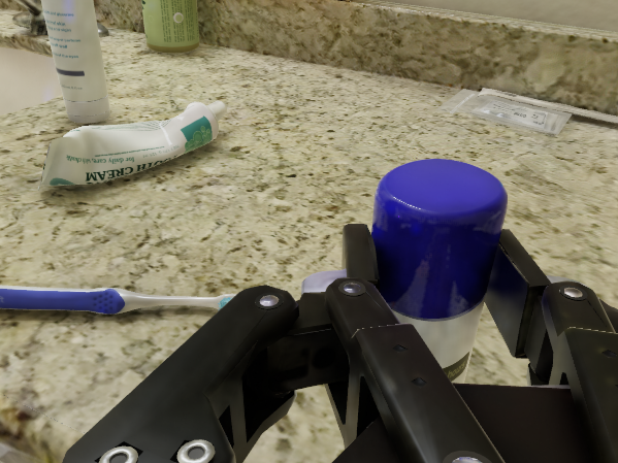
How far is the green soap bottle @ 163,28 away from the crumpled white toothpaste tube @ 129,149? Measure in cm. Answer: I get 34.3 cm.
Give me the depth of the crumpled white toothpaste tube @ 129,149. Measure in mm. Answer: Roughly 404 mm.
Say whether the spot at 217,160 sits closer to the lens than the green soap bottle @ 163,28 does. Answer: Yes
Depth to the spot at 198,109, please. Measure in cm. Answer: I'd say 44.9 cm.
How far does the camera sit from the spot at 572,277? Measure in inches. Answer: The spot at 572,277 sits about 12.8 in away.
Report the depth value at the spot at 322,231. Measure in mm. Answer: Roughly 360 mm from the viewpoint.
